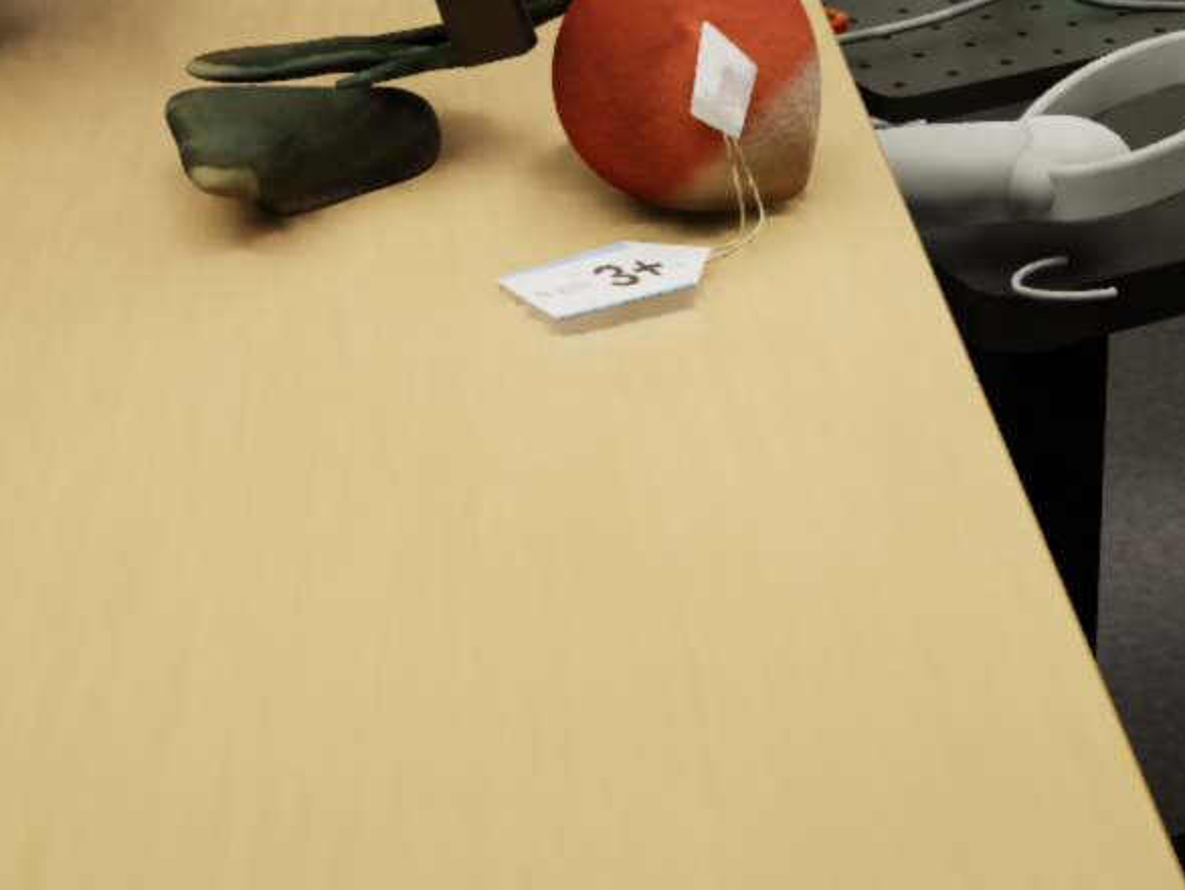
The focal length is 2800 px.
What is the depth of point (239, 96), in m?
0.746
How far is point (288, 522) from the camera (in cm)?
57.3
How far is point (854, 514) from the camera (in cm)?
57.9
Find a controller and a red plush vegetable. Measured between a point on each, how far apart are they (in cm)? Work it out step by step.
Controller: at (1082, 183), depth ≈ 92.6 cm
Red plush vegetable: at (686, 19), depth ≈ 70.6 cm
Difference in the image plane ≈ 13.9 cm
Depth difference = 92.6 - 70.6 = 22.0 cm
Straight-line distance = sqrt(difference in the image plane^2 + depth difference^2) = sqrt(13.9^2 + 22.0^2) = 26.0 cm
